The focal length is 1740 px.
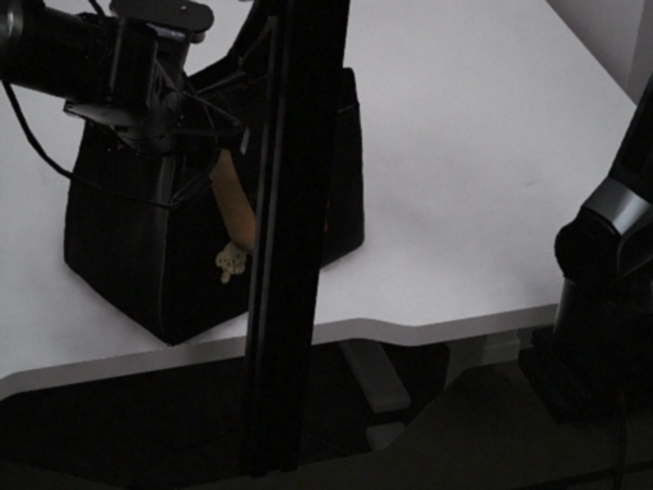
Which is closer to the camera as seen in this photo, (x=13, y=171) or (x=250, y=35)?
(x=250, y=35)

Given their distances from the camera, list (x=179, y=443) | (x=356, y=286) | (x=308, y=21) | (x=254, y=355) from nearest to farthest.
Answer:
(x=308, y=21)
(x=254, y=355)
(x=356, y=286)
(x=179, y=443)

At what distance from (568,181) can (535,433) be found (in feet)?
1.32

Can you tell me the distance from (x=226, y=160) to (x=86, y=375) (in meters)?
0.23

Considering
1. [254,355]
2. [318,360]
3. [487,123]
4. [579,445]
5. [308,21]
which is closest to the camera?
[308,21]

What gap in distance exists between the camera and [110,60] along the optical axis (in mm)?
1178

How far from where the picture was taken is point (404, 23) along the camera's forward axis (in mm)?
2020

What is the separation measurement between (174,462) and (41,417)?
21.0cm

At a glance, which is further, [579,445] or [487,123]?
[487,123]

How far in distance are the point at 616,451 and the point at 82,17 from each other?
0.59 m

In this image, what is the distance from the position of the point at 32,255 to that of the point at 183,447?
0.23 meters

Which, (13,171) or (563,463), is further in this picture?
(13,171)

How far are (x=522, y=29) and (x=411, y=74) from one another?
0.18 metres

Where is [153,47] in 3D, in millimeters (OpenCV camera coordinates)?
(-119, -136, 1201)

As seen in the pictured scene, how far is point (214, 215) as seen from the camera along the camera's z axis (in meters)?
1.51

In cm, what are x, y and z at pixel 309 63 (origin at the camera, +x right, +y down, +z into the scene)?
(-1.2, -12.3, 117.7)

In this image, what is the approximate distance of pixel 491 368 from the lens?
152.6 cm

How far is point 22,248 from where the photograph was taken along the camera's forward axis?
5.322 ft

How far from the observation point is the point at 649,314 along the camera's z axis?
1.41 m

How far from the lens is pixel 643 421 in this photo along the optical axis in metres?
1.49

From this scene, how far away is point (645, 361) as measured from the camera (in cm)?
144.7

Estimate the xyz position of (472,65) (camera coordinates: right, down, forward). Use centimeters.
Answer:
(16.5, -20.2, 195.9)

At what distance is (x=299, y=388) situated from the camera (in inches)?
53.05
